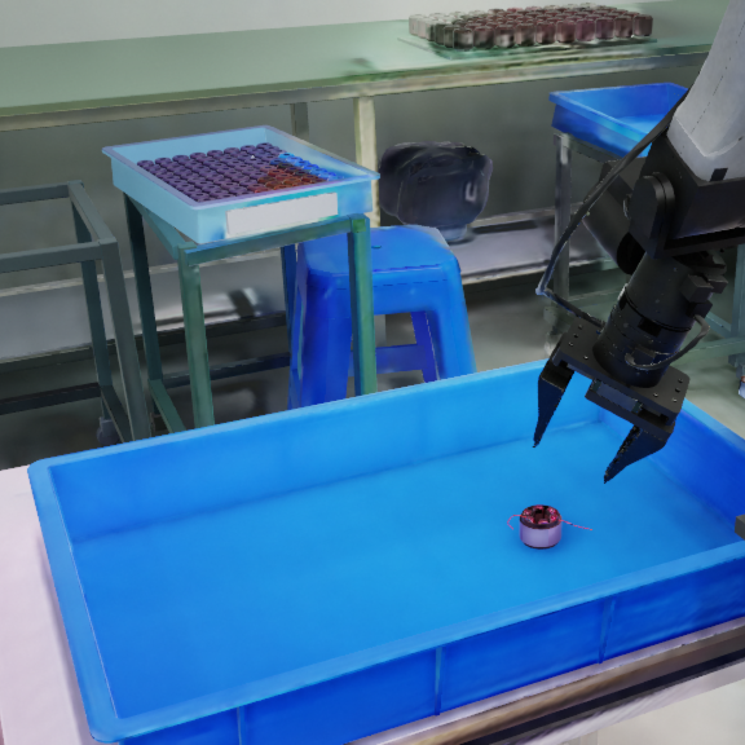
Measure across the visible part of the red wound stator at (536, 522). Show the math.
Actual span ≈ 4.0 cm
Endpoints: (523, 510), (558, 543)
Span in pixels = √((558 - 523)² + (543 - 510)²) = 48 px
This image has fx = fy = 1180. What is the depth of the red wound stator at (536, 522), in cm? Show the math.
Depth = focal length × actual span / span in pixels = 1180 × 4.0 / 48 = 98.3 cm
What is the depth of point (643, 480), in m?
1.094
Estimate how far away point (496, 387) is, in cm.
114.1
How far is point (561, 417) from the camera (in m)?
1.184
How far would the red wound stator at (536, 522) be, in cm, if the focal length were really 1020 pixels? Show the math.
Depth = focal length × actual span / span in pixels = 1020 × 4.0 / 48 = 85.0 cm
